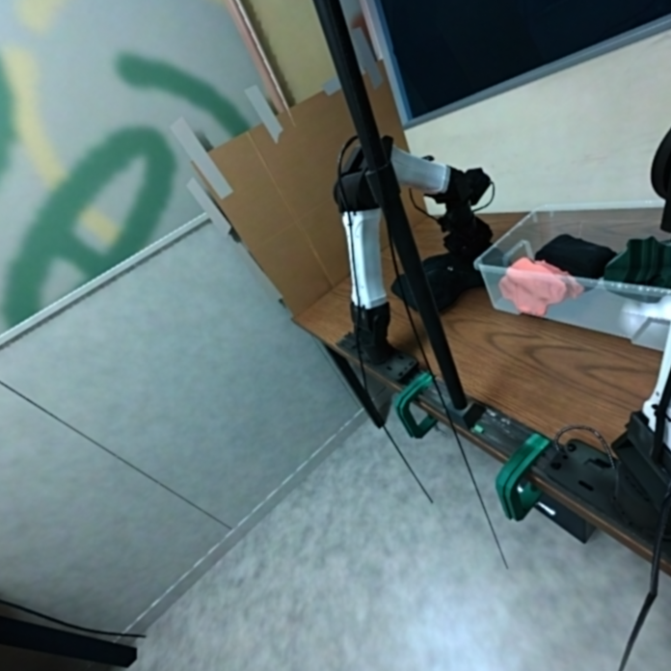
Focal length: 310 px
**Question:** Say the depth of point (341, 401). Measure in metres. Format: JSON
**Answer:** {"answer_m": 1.51}

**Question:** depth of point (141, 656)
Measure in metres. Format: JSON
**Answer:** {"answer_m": 1.26}

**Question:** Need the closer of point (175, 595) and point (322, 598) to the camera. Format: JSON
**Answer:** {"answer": "point (322, 598)"}

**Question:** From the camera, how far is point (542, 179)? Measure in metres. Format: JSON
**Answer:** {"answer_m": 0.93}

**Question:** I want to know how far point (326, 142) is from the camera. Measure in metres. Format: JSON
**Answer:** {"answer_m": 1.08}

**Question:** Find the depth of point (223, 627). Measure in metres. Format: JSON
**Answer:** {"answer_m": 1.20}

